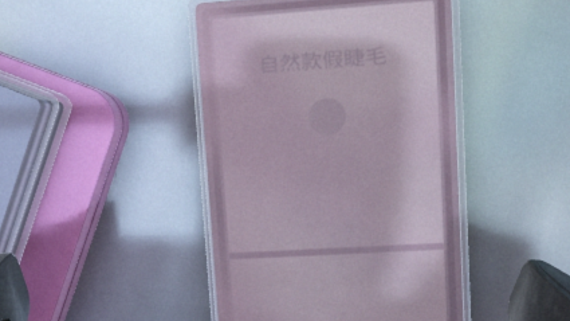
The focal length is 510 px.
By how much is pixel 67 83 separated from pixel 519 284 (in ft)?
0.406

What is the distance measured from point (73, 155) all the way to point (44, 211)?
0.061 ft

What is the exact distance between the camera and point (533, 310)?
9.3cm

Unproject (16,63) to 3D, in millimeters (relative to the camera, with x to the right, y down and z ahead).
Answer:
(-76, -27, 144)

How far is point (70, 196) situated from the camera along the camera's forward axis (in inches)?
5.73

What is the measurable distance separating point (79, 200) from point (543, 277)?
11.8cm

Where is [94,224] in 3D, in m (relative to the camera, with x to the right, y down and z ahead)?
(-0.059, 0.020, 0.156)

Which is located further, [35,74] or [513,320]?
[35,74]

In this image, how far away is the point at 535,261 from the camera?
0.097m

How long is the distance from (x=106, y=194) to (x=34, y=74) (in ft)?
0.133

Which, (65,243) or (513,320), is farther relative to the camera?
(65,243)

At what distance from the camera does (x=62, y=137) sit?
144 millimetres

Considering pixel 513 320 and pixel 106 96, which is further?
pixel 106 96

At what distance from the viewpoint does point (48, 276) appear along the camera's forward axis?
0.483 ft

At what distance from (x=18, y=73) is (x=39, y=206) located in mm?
38

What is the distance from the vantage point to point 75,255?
0.149m

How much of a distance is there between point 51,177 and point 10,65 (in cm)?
3.4

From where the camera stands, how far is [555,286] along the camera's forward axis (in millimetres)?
88

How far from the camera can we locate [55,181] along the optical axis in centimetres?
14.5

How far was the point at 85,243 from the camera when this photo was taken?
154 millimetres

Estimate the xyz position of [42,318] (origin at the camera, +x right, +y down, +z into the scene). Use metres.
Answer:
(-0.072, 0.047, 0.148)
